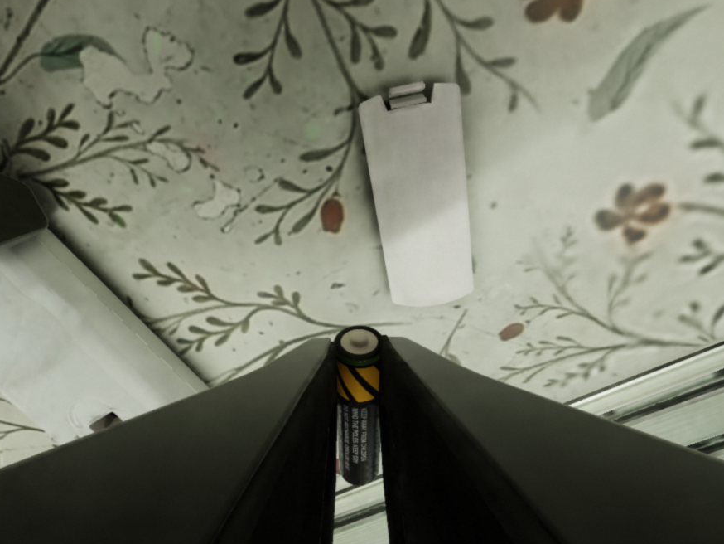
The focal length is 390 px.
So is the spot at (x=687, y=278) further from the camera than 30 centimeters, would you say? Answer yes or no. No
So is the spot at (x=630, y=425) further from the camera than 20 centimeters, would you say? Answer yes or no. No
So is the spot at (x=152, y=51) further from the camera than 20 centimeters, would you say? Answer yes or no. No
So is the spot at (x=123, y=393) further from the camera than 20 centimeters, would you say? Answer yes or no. No
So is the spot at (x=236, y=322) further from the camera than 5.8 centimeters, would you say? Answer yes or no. Yes
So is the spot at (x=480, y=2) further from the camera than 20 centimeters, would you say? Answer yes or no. No
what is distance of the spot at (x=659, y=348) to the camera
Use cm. About 13.2 centimeters
